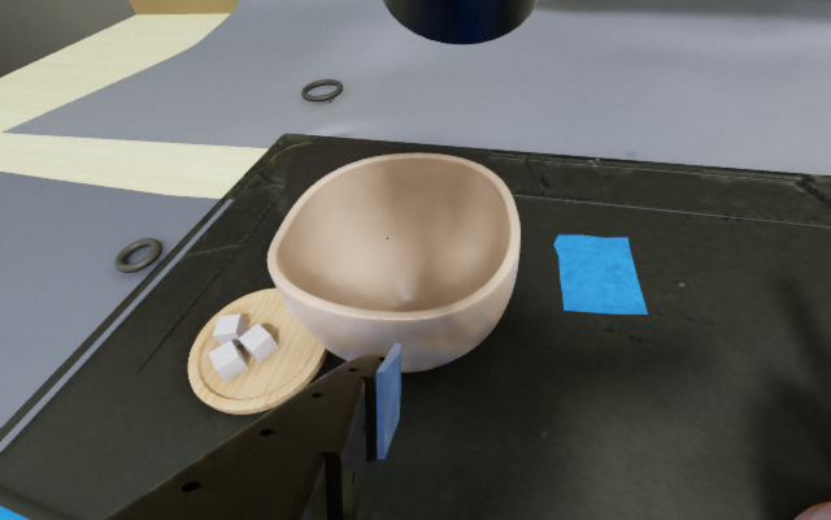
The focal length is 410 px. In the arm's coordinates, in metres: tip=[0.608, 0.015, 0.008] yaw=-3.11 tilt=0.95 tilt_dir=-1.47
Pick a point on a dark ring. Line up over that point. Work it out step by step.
Dark ring: at (140, 243)
Where the gripper would land: (472, 479)
Gap right in the picture: about -0.179 m
Gap up in the picture: about 0.130 m
Picture right, in the arm's axes = (cos(yaw), sin(yaw)) = (cos(-3.11), sin(-3.11)) = (-1.000, -0.032)
Picture up, in the arm's axes = (-sin(yaw), cos(yaw)) = (0.032, -1.000)
Move = gap right * picture right + gap up * picture up = -0.179 * (-1.000, -0.032) + 0.130 * (0.032, -1.000) = (0.183, -0.124) m
Goal = tip + move = (0.608, 0.015) + (0.183, -0.124) = (0.791, -0.109) m
Length of the move = sqrt(0.183^2 + (-0.124)^2) = 0.221 m
Lined up before the move (within 0.02 m)? 0.221 >= 0.02, so no
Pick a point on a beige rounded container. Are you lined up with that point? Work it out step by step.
Beige rounded container: at (414, 271)
Where the gripper would land: (472, 479)
Gap right in the picture: about -0.017 m
Gap up in the picture: about 0.082 m
Picture right, in the arm's axes = (cos(yaw), sin(yaw)) = (cos(-3.11), sin(-3.11)) = (-1.000, -0.032)
Picture up, in the arm's axes = (-sin(yaw), cos(yaw)) = (0.032, -1.000)
Move = gap right * picture right + gap up * picture up = -0.017 * (-1.000, -0.032) + 0.082 * (0.032, -1.000) = (0.020, -0.081) m
Goal = tip + move = (0.608, 0.015) + (0.020, -0.081) = (0.628, -0.066) m
Length of the move = sqrt(0.020^2 + (-0.081)^2) = 0.083 m
Lined up (within 0.02 m)? 0.083 >= 0.02, so no
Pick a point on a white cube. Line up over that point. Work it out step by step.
White cube: at (260, 338)
Where the gripper would land: (472, 479)
Gap right in the picture: about -0.082 m
Gap up in the picture: about 0.053 m
Picture right, in the arm's axes = (cos(yaw), sin(yaw)) = (cos(-3.11), sin(-3.11)) = (-1.000, -0.032)
Picture up, in the arm's axes = (-sin(yaw), cos(yaw)) = (0.032, -1.000)
Move = gap right * picture right + gap up * picture up = -0.082 * (-1.000, -0.032) + 0.053 * (0.032, -1.000) = (0.084, -0.050) m
Goal = tip + move = (0.608, 0.015) + (0.084, -0.050) = (0.692, -0.035) m
Length of the move = sqrt(0.084^2 + (-0.050)^2) = 0.098 m
Lined up before the move (within 0.02 m)? 0.098 >= 0.02, so no
